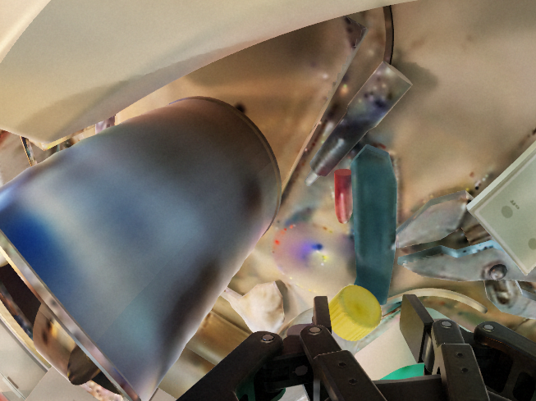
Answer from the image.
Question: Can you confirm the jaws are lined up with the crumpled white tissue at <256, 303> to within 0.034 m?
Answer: no

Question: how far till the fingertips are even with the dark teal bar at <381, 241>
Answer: about 1.3 cm

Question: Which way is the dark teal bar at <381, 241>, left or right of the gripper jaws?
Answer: right

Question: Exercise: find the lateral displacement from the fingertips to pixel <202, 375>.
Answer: 11.6 cm to the left

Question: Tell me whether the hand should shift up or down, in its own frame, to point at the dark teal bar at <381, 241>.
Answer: up

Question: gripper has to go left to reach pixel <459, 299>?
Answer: no

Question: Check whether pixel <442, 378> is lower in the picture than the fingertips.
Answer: yes

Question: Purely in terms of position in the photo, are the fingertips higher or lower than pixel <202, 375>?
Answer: higher

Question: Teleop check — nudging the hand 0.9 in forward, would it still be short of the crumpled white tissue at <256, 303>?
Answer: yes

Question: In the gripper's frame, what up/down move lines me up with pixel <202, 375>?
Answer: 8.1 cm down

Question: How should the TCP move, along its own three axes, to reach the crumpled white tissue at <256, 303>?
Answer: 6.9 cm to the left, 2.2 cm down, 5.7 cm forward

